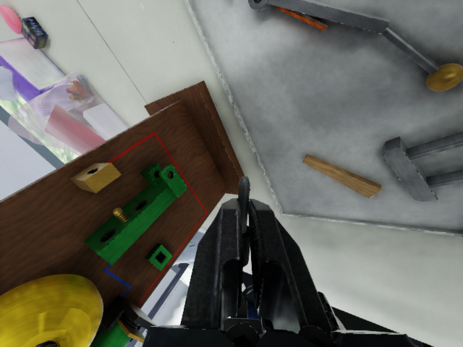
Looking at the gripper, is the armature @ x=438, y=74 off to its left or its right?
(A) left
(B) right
B
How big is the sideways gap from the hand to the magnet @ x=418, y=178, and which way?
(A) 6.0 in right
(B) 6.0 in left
A
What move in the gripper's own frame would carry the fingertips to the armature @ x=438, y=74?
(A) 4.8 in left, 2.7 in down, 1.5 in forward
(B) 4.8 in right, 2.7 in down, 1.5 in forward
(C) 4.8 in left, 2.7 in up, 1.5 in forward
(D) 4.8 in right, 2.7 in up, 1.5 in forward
D
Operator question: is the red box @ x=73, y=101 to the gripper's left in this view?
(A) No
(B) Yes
B
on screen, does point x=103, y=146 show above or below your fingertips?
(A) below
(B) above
B
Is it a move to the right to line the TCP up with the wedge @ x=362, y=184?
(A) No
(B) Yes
B
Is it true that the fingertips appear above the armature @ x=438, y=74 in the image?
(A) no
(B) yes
A
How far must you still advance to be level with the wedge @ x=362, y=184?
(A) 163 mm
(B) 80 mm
B
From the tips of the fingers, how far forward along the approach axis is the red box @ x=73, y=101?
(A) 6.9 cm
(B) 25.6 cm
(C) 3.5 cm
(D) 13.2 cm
B
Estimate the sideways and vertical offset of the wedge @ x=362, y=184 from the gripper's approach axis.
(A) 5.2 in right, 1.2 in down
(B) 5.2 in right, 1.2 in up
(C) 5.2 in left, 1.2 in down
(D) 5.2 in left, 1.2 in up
A
